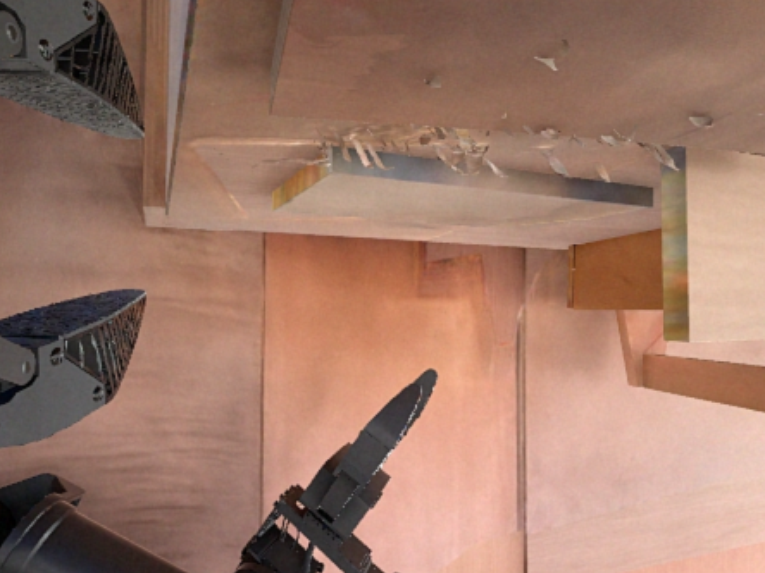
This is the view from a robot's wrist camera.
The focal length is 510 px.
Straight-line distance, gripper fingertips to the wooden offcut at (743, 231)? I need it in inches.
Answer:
13.2
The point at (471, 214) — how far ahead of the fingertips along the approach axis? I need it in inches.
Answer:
9.3
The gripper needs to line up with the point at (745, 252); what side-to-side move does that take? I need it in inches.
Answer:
12.3 right
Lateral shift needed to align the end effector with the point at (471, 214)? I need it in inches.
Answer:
6.9 right
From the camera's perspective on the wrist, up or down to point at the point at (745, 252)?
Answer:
down
